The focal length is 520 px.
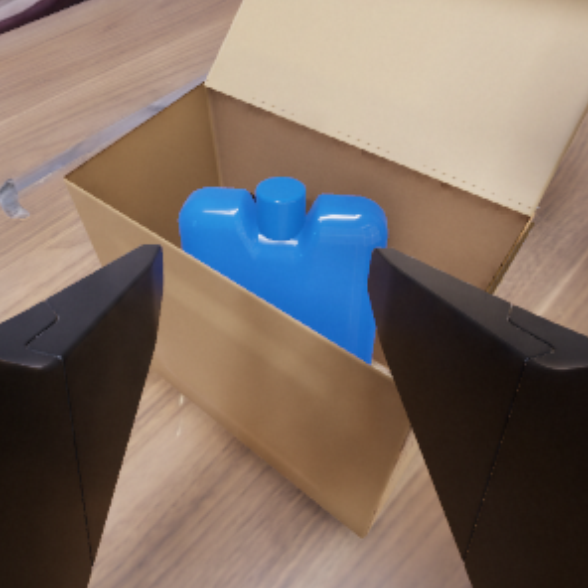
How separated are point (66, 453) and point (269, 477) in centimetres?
23.2

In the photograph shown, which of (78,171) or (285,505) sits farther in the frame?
(285,505)

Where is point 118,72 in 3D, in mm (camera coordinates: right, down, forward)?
(-189, -236, 503)

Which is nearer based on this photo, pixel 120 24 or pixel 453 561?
pixel 453 561

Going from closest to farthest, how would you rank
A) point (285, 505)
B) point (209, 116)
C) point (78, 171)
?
point (78, 171), point (209, 116), point (285, 505)

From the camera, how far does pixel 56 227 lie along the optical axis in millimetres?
378

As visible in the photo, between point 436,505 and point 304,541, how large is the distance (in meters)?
0.067

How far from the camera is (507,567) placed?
74 mm

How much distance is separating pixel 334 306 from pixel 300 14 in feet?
0.425

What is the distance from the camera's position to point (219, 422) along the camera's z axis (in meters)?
0.291

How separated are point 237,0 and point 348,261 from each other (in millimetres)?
531

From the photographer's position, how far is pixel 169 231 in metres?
0.268

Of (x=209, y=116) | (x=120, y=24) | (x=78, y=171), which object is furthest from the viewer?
(x=120, y=24)

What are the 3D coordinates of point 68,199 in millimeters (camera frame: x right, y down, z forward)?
(-185, -78, 395)

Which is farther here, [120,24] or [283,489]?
[120,24]

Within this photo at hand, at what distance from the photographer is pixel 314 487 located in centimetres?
25.8

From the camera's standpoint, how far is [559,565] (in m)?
0.065

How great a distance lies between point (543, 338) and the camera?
0.235ft

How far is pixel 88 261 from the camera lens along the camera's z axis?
360mm

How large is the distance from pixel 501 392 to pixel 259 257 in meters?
0.156

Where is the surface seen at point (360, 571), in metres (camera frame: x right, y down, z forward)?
(0.028, 0.125, 0.261)

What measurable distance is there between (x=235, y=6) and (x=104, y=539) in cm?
57.5

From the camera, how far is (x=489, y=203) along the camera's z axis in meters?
0.191
